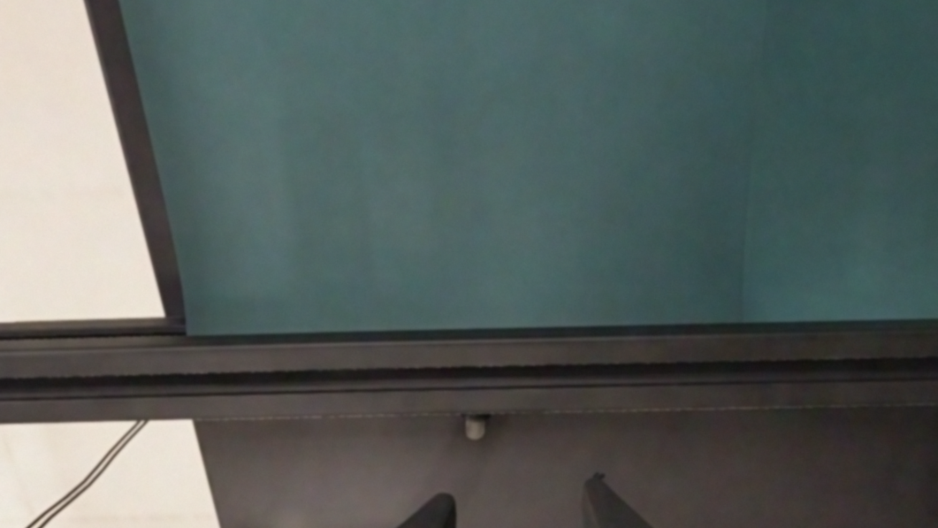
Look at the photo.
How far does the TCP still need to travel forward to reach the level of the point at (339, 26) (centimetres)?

7.0 centimetres more.

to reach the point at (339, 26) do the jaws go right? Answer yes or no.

no

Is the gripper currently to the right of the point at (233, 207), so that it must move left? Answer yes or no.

yes

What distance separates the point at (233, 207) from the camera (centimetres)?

Somewhere near 16.9 centimetres.

